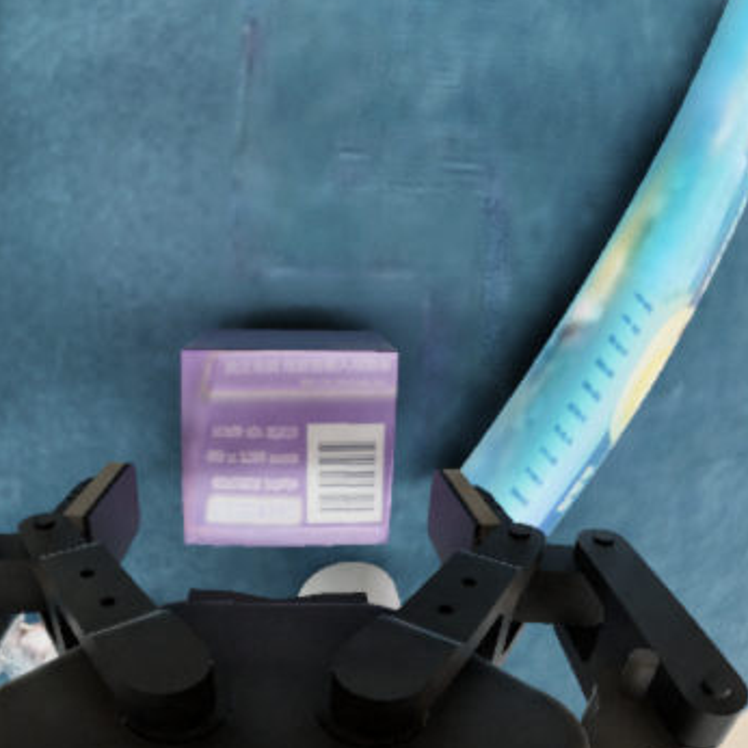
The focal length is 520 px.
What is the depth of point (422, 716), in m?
0.054
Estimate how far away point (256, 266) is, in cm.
19.3
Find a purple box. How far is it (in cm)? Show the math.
Pixel: (279, 413)
Opposite edges: (182, 436), (395, 436)
Size in pixels = 395 − 182 = 213 px
Actual size ≈ 6.7 cm
Depth = focal length × actual size / size in pixels = 520 × 6.7 / 213 = 16.4 cm
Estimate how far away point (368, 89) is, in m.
0.181
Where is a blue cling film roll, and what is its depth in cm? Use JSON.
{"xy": [740, 98], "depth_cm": 14.6}
